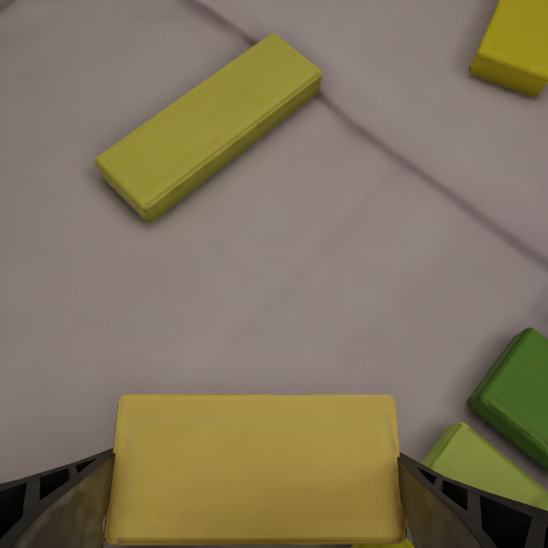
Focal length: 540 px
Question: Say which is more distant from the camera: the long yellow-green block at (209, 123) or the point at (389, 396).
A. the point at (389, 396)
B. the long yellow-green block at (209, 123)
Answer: B. the long yellow-green block at (209, 123)

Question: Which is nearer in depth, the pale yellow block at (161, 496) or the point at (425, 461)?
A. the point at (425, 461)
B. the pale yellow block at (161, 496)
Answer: B. the pale yellow block at (161, 496)

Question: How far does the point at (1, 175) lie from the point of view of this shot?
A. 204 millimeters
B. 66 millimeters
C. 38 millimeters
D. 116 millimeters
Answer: A. 204 millimeters

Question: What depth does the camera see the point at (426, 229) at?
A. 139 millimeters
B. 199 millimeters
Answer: B. 199 millimeters

